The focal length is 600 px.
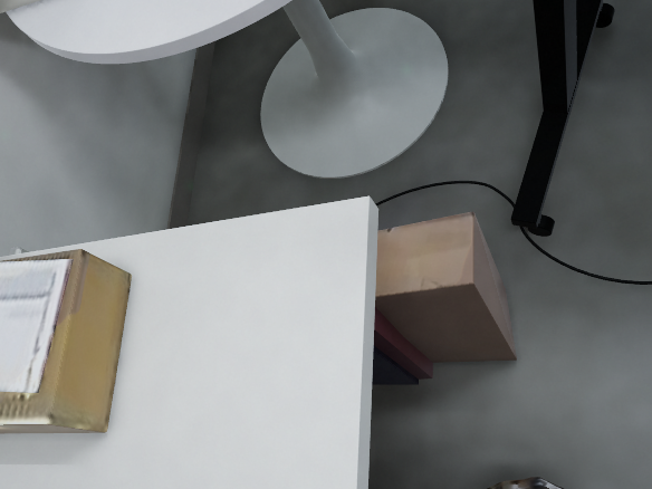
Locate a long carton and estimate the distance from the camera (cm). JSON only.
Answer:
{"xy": [86, 314], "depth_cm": 62.6}

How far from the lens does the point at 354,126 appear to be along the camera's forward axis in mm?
1574

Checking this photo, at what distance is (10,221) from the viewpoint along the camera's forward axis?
3.821 ft

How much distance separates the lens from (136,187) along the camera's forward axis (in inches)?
60.18

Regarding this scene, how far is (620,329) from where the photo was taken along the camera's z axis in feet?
3.88

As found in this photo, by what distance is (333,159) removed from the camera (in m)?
1.58

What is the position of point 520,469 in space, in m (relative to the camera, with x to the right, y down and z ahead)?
(0.380, 0.439, 1.149)

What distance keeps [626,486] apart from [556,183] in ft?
2.09

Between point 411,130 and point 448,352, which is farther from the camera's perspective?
point 411,130

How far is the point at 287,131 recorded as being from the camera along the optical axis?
5.488 ft

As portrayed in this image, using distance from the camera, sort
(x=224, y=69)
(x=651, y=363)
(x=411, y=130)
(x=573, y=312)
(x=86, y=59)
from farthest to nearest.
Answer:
(x=224, y=69) → (x=411, y=130) → (x=573, y=312) → (x=651, y=363) → (x=86, y=59)

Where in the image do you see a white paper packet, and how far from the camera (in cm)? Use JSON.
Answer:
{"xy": [1, 351], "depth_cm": 61.6}

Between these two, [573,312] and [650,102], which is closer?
[573,312]

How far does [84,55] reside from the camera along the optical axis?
3.035 feet

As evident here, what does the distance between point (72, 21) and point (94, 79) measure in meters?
0.49

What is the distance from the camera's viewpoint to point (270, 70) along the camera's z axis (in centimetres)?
180.9

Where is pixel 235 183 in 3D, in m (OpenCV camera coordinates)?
(-0.256, -0.170, 1.695)

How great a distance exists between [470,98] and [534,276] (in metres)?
0.49

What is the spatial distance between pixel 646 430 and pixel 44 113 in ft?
4.43
